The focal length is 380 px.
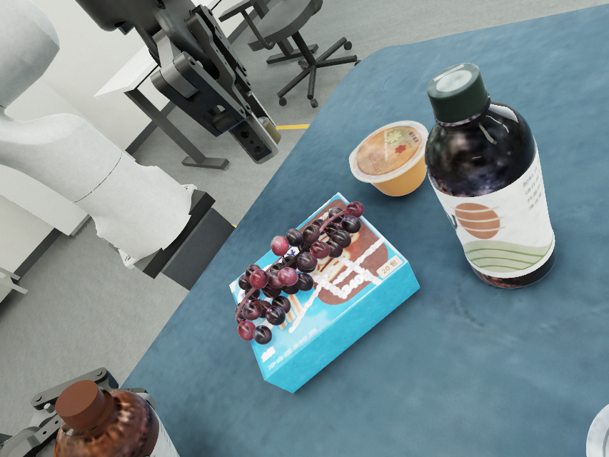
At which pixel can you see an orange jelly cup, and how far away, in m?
(386, 163), 0.400 m

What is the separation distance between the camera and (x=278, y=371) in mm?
329

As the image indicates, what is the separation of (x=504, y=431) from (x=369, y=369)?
11.3cm

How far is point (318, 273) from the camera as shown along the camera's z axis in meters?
0.367

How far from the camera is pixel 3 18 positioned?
457 millimetres

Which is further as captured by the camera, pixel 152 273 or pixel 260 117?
pixel 152 273

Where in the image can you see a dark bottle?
[508, 186]

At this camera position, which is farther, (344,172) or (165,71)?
(344,172)

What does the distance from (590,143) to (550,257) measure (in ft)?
0.459

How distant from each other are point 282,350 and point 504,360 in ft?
0.589

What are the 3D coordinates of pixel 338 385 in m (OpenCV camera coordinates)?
(0.031, 0.143, 0.341)

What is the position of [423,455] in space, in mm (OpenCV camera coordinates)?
(86, 166, 272)

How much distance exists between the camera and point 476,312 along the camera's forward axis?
1.022 ft

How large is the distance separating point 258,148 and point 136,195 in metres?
0.386

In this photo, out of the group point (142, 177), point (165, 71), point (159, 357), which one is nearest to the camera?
point (165, 71)

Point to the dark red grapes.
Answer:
(275, 284)

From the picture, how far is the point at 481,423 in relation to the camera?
0.264 metres

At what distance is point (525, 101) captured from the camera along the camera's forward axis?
42.0cm

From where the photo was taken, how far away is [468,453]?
0.845ft

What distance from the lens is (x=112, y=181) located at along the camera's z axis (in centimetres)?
57.7
